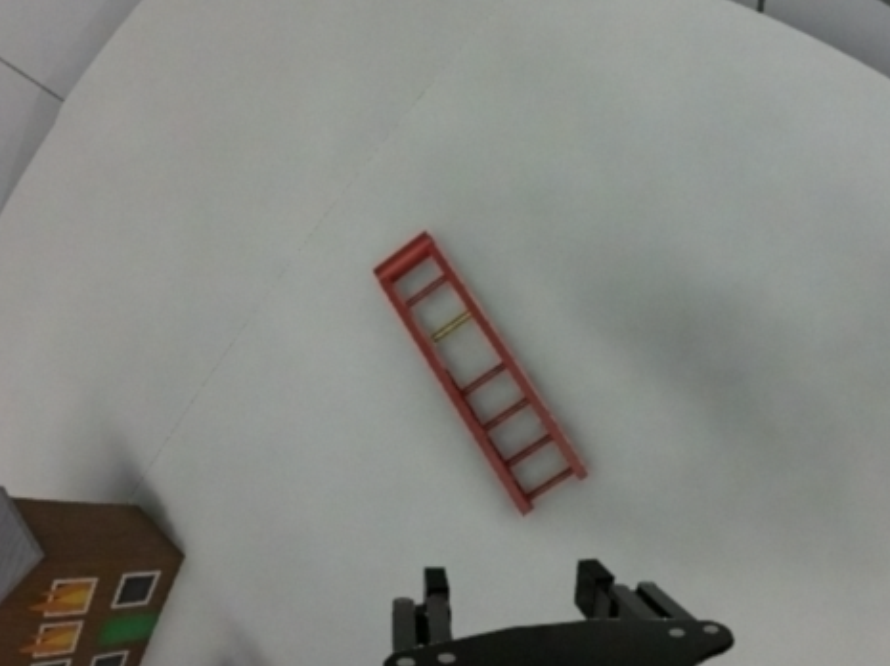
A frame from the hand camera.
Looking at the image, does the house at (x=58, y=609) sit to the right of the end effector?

no

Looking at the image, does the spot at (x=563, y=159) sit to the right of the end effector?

yes

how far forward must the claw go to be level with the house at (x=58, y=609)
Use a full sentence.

The forward offset of the house at (x=58, y=609) from the gripper's fingertips along the gripper's axis is 10.8 cm.

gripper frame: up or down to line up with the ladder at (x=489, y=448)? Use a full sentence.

For pointing at the ladder at (x=489, y=448), the required vertical shift in the end effector's frame is up.

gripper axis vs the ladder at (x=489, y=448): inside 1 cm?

no

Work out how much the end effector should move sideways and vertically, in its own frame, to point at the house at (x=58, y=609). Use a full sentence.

The alignment correction needed for the house at (x=58, y=609) in the tool frame is 26.6 cm to the left and 8.8 cm down.

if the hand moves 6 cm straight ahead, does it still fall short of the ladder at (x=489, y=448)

yes

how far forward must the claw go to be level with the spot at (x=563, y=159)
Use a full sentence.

The along-axis distance from the fingertips to the spot at (x=563, y=159) works out to 14.0 cm.

